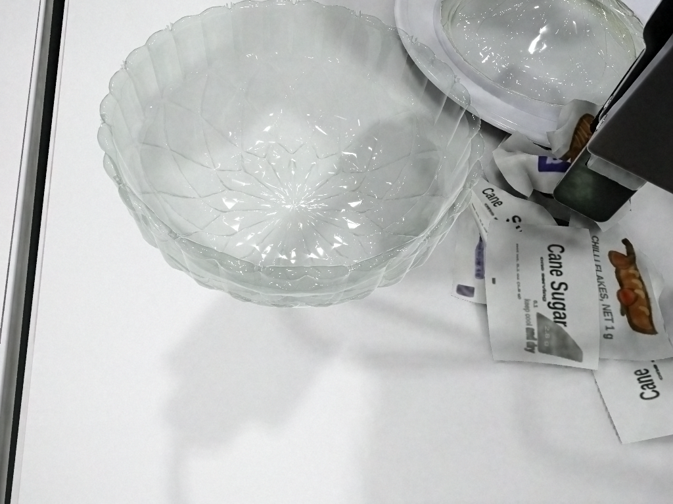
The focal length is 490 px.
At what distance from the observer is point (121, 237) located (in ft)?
0.638

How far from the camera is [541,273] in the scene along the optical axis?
0.627 feet

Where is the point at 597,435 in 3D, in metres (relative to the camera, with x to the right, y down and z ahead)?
(0.092, 0.065, 0.174)

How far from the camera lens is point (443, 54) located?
262 mm

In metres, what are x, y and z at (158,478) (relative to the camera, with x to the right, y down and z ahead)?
(-0.055, 0.070, 0.152)

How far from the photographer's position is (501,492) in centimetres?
16.1

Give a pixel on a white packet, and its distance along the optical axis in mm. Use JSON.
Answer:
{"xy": [519, 154], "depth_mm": 208}

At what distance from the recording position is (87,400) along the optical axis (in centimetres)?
16.2

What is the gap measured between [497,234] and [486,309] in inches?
1.18

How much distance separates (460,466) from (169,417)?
97mm

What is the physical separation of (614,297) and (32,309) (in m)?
0.216

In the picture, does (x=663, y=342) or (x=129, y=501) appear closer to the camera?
(x=129, y=501)

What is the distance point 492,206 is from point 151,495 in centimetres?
16.0

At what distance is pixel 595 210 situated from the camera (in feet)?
0.588

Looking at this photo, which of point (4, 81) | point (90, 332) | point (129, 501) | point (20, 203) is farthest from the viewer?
point (4, 81)

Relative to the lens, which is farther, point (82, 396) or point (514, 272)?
point (514, 272)

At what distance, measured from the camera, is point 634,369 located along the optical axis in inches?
7.15

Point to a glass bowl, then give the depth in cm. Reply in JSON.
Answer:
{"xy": [320, 132], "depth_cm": 22.3}

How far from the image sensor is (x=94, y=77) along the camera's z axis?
0.239 m
